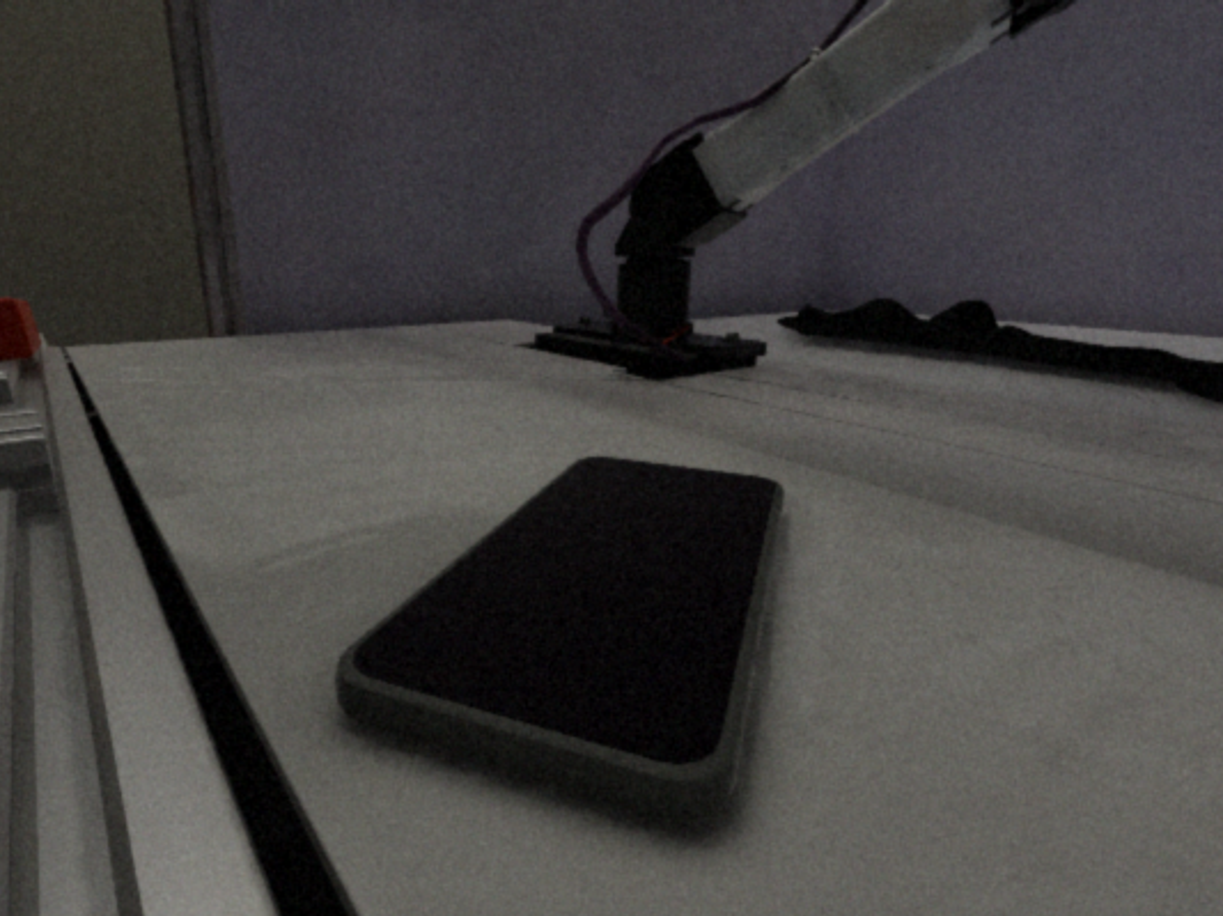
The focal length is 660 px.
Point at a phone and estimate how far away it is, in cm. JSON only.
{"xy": [606, 609], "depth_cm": 14.2}
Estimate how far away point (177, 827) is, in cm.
9.7
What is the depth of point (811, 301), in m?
1.260
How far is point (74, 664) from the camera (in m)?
0.158
